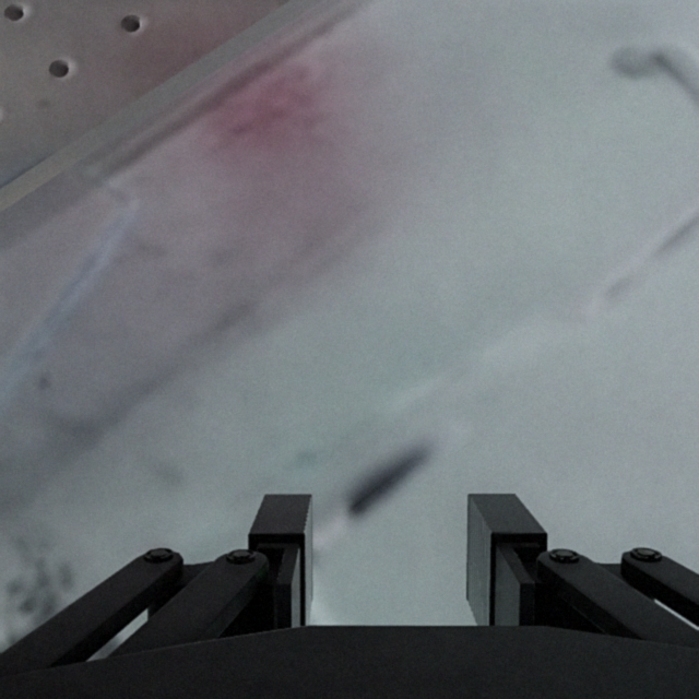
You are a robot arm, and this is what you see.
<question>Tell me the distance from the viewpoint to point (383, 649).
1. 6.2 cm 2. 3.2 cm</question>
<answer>1. 6.2 cm</answer>
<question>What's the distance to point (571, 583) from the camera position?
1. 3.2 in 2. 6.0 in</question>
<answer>1. 3.2 in</answer>
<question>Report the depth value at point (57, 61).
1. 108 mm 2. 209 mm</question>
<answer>2. 209 mm</answer>
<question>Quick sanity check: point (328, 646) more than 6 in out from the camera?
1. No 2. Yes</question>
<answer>1. No</answer>
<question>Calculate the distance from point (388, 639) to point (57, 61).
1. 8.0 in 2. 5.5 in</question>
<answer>1. 8.0 in</answer>
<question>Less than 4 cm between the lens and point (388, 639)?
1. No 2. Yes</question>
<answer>1. No</answer>
